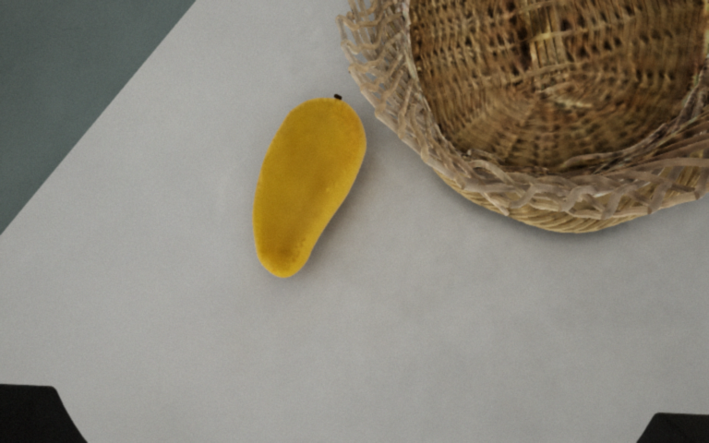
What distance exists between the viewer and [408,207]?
23.8cm

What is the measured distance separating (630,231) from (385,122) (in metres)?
0.154

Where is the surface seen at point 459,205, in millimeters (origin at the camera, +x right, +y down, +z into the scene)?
(71, -11, 227)

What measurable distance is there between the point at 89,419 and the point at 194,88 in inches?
12.32

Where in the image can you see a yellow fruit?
(319, 168)

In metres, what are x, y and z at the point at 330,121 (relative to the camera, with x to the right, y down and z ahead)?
(-0.015, -0.063, 0.213)

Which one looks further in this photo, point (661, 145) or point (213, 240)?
point (213, 240)

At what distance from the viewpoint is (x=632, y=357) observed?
0.596 ft

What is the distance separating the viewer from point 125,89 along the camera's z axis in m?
0.366

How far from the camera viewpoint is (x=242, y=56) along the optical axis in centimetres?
32.0

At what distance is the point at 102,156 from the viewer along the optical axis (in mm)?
355

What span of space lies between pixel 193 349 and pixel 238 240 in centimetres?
9.4

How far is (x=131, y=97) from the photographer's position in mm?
360

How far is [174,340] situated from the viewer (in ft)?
0.913

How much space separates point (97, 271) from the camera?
0.323m

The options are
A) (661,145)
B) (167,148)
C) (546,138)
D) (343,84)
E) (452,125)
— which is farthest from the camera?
(167,148)

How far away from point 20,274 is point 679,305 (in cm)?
55.8

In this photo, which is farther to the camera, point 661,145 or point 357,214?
point 357,214
